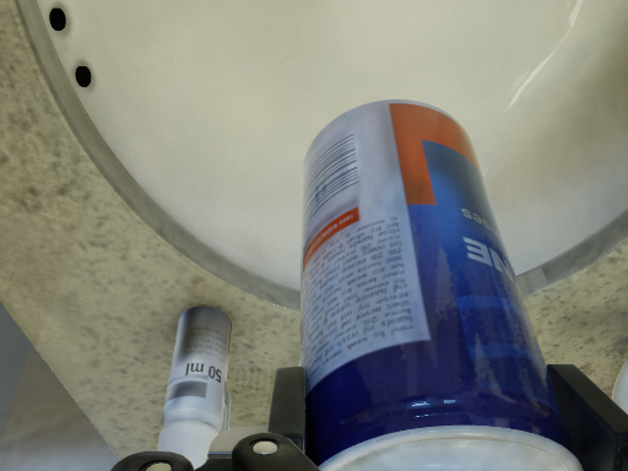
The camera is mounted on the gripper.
Input: How far vertically does the white capped small bottle at pixel [204, 402] sit from the gripper's forward line, in the gripper's own frame?
[A] down: 94 mm [B] up: 94 mm
Output: A
Input: Give the horizontal offset in the image from the fingertips to the white capped small bottle at pixel [204, 402].
[A] right: 89 mm [B] left: 89 mm
Output: B
Input: 100 mm forward along the gripper axis — would that still leave it short of the white capped small bottle at pixel [204, 402]?
[A] Yes [B] No
Output: A
